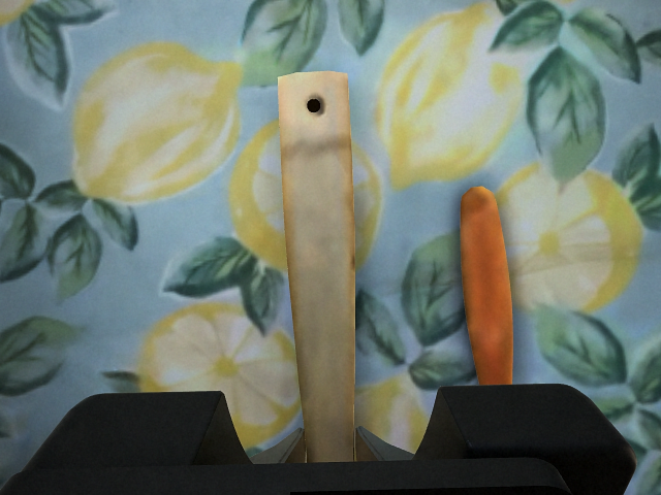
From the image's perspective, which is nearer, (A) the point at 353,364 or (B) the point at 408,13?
(A) the point at 353,364

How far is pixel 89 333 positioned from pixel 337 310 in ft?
0.411

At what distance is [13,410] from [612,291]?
0.296 m

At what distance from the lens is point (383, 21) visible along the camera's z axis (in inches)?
6.66

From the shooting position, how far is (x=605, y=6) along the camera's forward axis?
0.556 feet

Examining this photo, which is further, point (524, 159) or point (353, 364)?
point (524, 159)

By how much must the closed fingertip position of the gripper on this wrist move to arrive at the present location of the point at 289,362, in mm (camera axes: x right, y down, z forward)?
(-19, -21, 28)

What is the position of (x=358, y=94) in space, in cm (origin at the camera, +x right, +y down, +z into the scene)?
(1.3, -7.2, 17.1)

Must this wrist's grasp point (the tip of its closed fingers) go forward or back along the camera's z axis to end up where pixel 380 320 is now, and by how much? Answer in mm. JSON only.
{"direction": "forward", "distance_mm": 26}

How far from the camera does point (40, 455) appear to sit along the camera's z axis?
4.1 centimetres

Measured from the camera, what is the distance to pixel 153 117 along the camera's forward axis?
17.0 cm

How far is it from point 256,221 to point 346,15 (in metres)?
0.104

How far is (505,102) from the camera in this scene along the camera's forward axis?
17.2 cm

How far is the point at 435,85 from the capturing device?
0.560ft

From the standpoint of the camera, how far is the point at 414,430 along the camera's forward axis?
17.8 centimetres

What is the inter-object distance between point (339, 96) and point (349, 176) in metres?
0.030

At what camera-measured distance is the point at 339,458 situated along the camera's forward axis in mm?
144

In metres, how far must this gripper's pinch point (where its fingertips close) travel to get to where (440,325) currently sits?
0.073

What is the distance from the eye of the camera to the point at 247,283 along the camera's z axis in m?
0.174

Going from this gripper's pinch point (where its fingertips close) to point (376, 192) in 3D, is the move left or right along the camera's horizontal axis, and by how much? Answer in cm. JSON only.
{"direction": "right", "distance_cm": 2.3}

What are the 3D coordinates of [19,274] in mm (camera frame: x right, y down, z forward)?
(-148, 13, 173)

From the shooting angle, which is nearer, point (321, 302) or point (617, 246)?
point (321, 302)

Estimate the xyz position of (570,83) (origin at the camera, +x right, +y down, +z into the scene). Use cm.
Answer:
(11.3, -7.8, 17.1)

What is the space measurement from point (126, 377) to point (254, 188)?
0.111 m

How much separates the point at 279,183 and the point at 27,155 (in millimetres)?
119
